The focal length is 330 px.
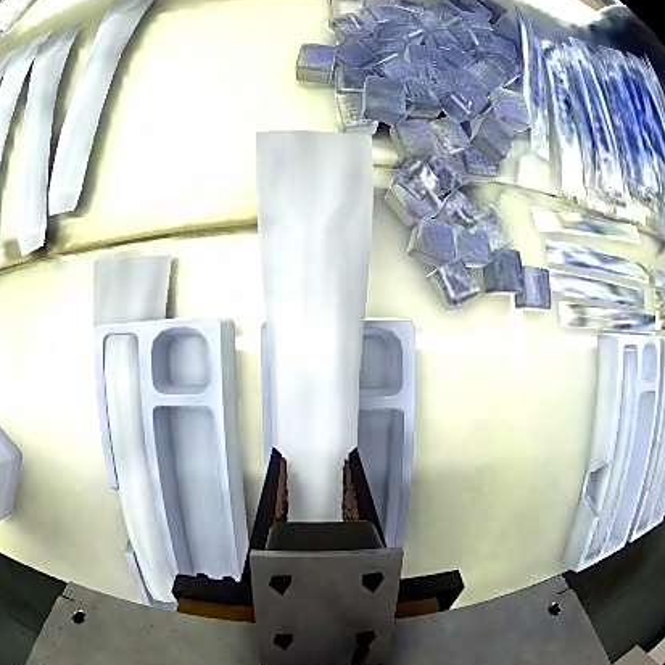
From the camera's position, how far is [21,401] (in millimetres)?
186

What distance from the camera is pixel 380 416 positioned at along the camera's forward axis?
21.2cm

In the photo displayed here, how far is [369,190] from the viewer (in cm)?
14.6

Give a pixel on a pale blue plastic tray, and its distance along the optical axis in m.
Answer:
[200,509], 0.197 m

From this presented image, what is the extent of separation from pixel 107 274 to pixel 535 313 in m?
0.32

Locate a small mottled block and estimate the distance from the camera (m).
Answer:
[419, 182], 0.205 m

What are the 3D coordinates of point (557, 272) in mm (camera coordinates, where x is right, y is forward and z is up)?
(190, 226, 53)

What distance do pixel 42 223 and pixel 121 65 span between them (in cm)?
15.8

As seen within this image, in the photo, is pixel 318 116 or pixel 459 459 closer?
pixel 318 116

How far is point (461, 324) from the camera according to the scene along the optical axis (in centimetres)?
22.1

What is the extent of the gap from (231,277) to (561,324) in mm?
261

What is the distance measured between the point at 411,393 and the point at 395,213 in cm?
12.5

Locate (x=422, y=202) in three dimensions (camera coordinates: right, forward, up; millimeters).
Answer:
(62, 205, 89)

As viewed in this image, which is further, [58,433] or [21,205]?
[58,433]

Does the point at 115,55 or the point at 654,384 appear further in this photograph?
the point at 654,384

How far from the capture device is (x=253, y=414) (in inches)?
8.10

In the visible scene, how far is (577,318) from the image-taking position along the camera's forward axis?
0.23 metres

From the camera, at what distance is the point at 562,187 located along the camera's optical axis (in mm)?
215

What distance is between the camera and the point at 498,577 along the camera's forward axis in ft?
0.72
